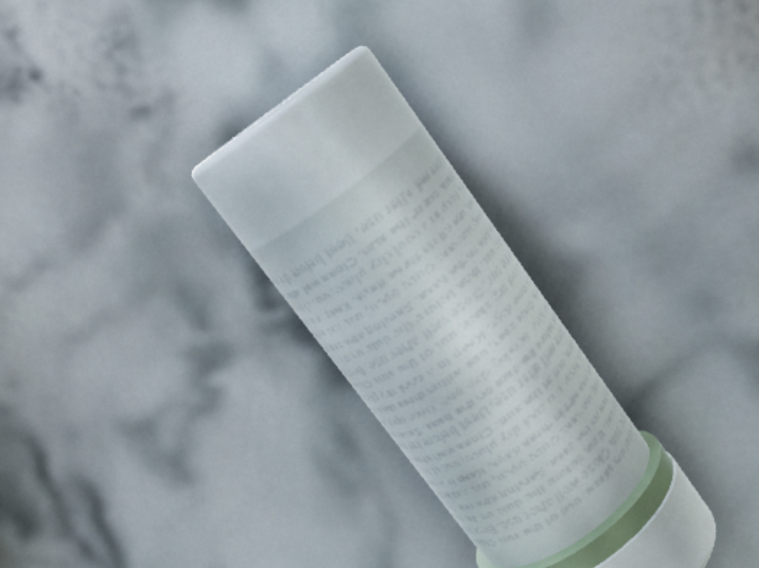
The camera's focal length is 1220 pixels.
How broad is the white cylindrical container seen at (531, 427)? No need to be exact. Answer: approx. 3 cm
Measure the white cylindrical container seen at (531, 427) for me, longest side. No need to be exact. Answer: approx. 7 cm
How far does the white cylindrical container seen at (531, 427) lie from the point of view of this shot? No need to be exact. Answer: approx. 16 cm
